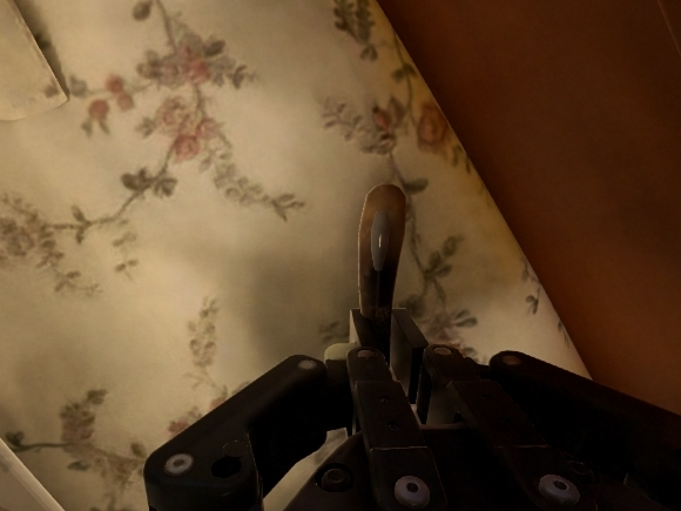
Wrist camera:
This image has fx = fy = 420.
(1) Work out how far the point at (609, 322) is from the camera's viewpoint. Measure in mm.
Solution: 196 mm.
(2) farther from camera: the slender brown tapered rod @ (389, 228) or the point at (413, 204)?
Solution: The point at (413, 204).
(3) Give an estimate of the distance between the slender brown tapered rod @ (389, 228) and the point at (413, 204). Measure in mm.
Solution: 51 mm.
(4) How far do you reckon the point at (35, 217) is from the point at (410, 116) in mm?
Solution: 169 mm.
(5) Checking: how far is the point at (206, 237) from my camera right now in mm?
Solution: 174 mm.
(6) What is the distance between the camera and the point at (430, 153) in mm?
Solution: 197 mm.
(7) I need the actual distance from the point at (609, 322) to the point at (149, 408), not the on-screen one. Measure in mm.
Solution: 215 mm.
